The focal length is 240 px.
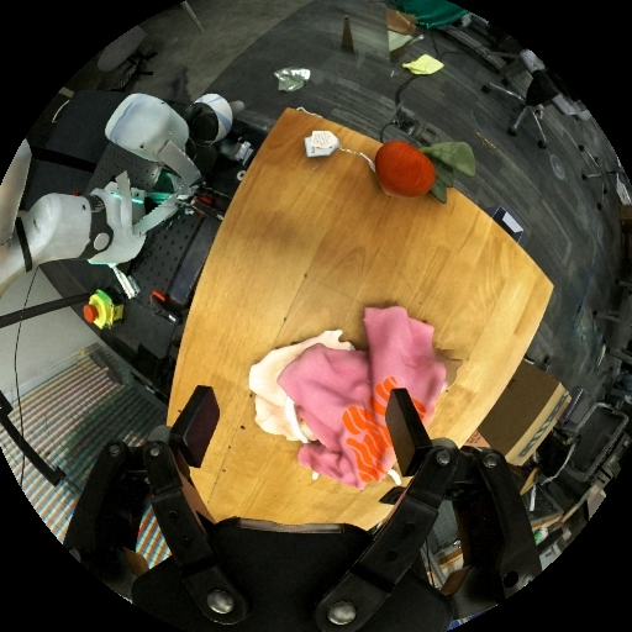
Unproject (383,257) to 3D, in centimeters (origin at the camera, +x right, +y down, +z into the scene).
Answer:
(9.2, -8.0, 30.7)

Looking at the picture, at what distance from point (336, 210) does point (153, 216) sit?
34.0cm

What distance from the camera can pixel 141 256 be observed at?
1.367ft

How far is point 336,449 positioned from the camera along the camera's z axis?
0.306m

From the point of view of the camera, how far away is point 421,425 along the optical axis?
3.10 inches

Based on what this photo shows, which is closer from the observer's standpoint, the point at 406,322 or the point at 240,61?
the point at 406,322

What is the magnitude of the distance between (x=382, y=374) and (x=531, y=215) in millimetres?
1797

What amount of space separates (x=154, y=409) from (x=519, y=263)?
1.765m

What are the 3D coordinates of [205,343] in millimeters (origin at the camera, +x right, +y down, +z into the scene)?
(-174, 44, 342)

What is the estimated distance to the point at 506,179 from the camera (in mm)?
1000

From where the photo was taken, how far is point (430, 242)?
299mm

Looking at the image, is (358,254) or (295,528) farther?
(358,254)

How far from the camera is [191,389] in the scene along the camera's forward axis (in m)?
0.363

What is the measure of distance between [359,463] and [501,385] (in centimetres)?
32.9

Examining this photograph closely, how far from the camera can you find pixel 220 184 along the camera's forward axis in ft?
1.310

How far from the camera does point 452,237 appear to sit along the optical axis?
29.6 cm

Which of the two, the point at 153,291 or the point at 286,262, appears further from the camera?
the point at 153,291
